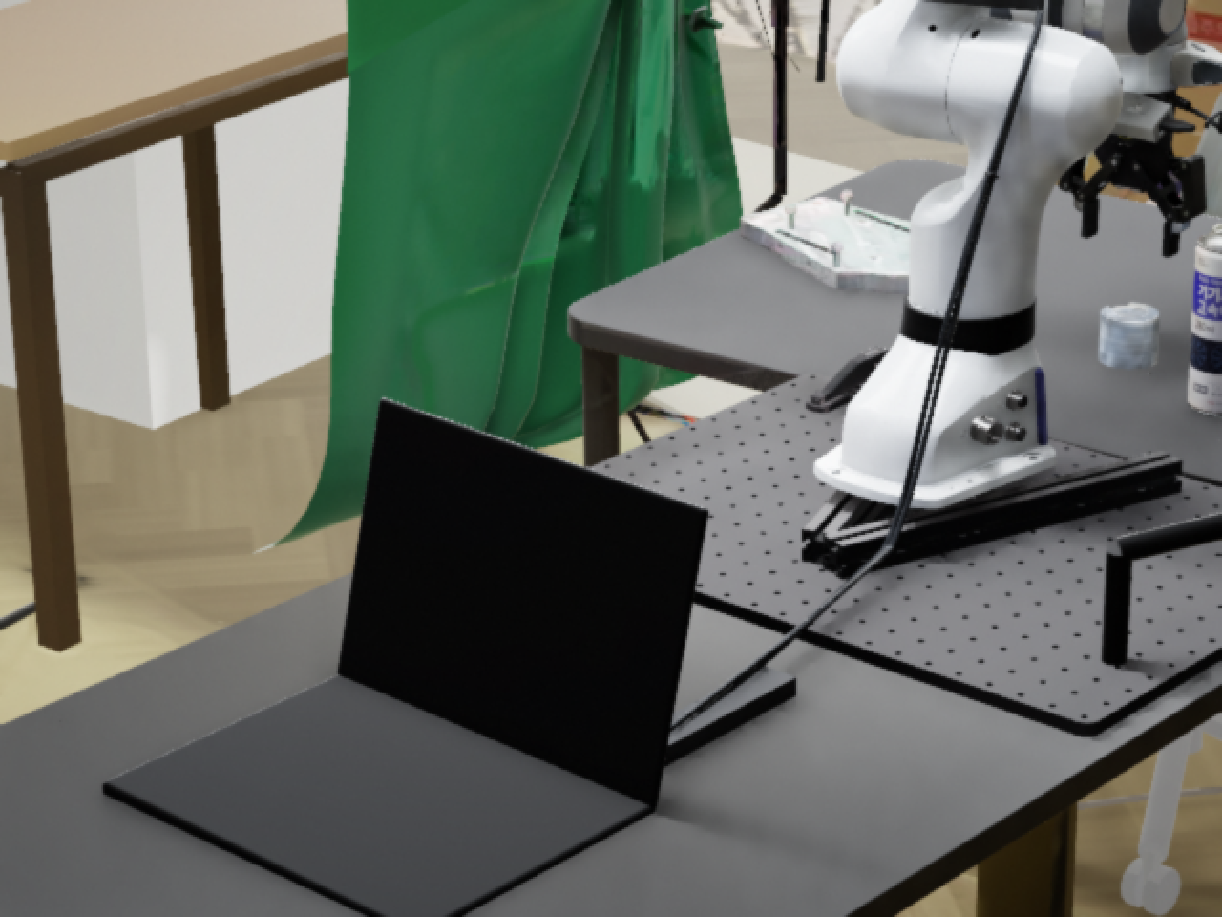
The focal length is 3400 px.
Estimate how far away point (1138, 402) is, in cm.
329.5
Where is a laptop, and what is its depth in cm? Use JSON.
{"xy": [474, 579], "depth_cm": 262.0}
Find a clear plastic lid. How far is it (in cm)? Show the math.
Position in the image: (1133, 342)
Edges: (1099, 335), (1158, 335)
Size in pixels = 1158 - 1099 = 59 px
True size: about 5.8 cm
Distance = focal length * true size / size in pixels = 3400 * 5.8 / 59 = 334.2 cm
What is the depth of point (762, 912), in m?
2.37
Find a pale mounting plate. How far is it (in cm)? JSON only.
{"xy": [842, 253], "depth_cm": 365.6}
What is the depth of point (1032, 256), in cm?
291.8
